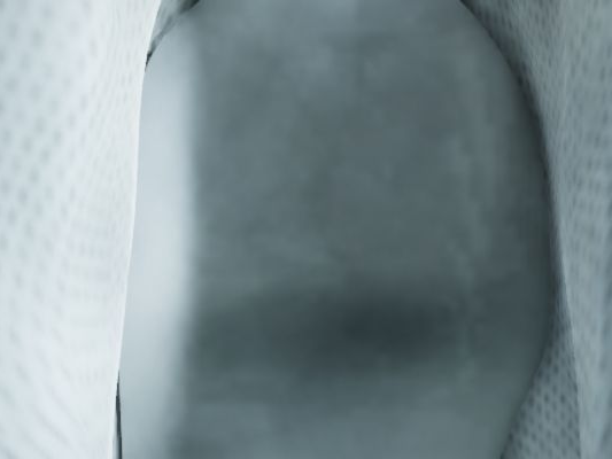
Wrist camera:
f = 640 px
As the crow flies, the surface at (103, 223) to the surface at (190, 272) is 43 mm.
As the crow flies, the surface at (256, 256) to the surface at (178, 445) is 35 mm.
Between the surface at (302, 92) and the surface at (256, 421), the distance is 54 mm.
